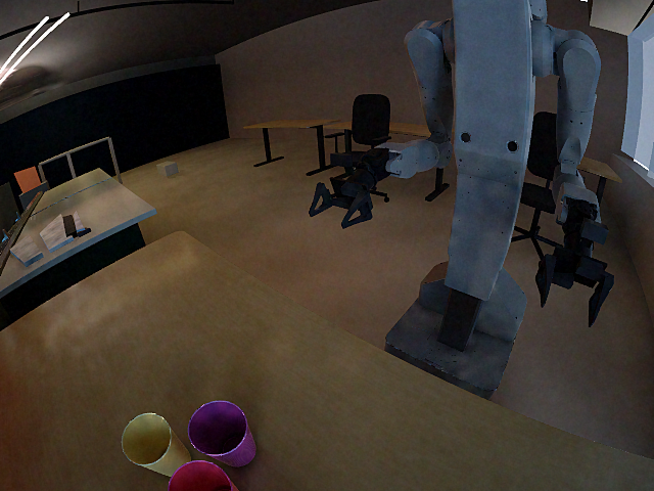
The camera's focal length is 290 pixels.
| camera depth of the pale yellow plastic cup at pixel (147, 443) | 27 centimetres |
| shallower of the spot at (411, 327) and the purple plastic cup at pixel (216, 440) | The purple plastic cup at pixel (216, 440) |
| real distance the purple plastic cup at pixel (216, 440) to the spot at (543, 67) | 97 centimetres |
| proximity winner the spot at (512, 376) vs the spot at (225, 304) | The spot at (225, 304) |
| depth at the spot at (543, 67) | 45 centimetres |
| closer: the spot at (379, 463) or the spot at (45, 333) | The spot at (379, 463) |
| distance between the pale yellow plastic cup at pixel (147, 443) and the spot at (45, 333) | 54 centimetres |
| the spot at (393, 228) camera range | 243 centimetres |
